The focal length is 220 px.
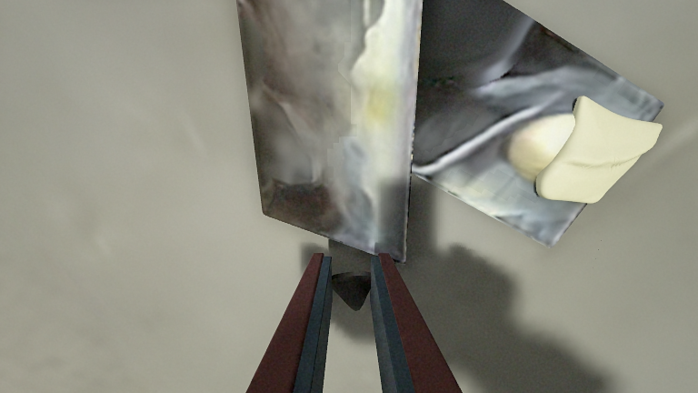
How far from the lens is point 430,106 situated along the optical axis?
0.09 metres

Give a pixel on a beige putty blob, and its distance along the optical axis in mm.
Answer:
[611, 135], 87 mm

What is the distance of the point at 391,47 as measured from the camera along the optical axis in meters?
0.08

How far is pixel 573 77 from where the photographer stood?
90 millimetres

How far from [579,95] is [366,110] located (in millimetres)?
88

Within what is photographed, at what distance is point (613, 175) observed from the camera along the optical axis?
0.09 m

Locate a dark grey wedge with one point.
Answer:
[353,287]

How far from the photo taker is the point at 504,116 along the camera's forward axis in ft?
0.31

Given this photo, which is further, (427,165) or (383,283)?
(427,165)

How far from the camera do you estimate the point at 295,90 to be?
0.09m

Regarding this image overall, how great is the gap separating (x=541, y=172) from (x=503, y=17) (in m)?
0.06

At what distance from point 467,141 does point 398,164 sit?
0.03m

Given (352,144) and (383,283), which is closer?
(383,283)

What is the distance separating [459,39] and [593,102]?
0.193 feet

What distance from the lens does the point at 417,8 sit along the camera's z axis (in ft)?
0.27

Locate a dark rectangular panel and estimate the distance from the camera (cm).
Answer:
(502,90), 9.1 cm

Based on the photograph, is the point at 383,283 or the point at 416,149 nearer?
the point at 383,283

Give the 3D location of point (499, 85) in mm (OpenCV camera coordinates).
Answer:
(61, -45, 91)

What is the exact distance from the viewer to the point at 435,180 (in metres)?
0.10

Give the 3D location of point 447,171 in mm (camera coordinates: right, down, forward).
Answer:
(44, -11, 99)
